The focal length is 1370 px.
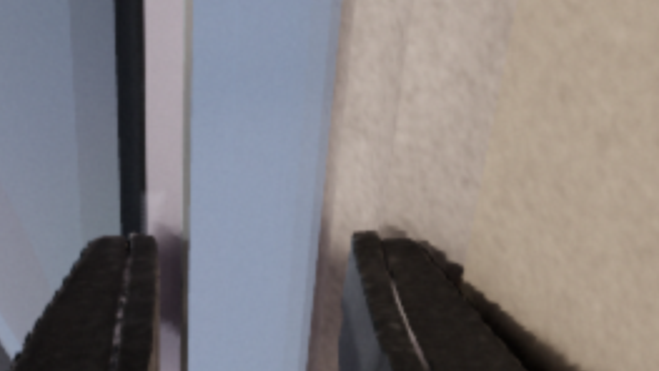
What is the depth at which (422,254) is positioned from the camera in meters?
0.100

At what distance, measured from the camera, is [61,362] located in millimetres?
82

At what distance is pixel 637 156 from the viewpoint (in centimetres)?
7.7

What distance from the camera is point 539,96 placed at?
83 millimetres

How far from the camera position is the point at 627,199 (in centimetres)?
7.8

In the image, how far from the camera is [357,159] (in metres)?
0.107

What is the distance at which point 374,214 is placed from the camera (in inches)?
4.23

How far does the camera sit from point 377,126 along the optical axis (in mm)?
103

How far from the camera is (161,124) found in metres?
0.099
